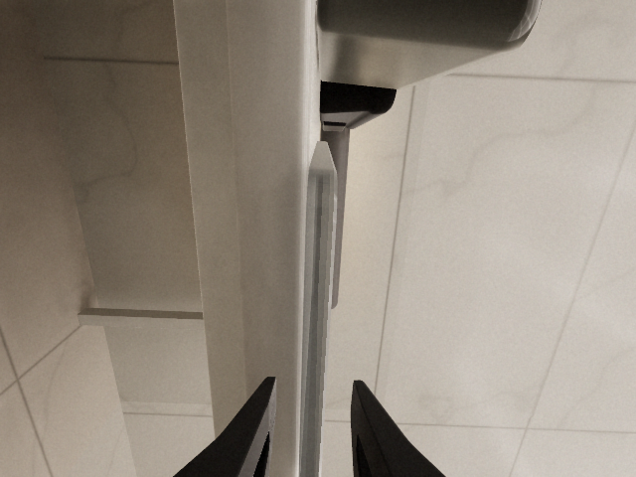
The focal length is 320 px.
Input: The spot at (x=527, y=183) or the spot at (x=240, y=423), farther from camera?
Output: That would be the spot at (x=527, y=183).
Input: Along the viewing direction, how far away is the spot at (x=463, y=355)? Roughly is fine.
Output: Looks like 113 cm.
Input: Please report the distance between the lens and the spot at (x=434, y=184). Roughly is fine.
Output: Approximately 93 cm.
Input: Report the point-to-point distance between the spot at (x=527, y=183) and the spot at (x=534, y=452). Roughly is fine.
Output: Roughly 111 cm.
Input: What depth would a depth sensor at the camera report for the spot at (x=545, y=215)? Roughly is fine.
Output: About 96 cm from the camera.
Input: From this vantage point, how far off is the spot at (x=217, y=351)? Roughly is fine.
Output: I'd say 21 cm.
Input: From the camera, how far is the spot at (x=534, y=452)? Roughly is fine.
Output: Maybe 129 cm.
